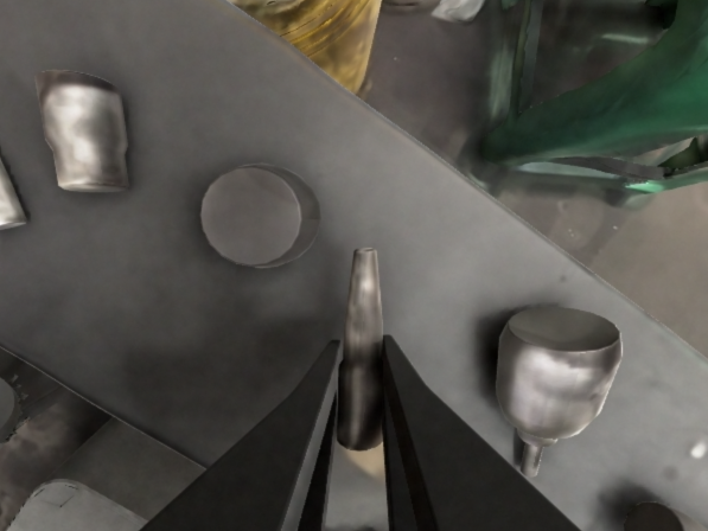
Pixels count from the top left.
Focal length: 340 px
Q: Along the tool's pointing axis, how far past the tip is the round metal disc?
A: 2.8 centimetres
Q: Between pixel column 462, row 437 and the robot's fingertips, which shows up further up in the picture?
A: the robot's fingertips
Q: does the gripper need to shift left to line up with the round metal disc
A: yes
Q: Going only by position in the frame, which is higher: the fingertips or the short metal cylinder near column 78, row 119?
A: the short metal cylinder near column 78, row 119
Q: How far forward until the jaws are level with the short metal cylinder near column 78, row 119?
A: 3.3 centimetres
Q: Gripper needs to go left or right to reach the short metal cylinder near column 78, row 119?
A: left
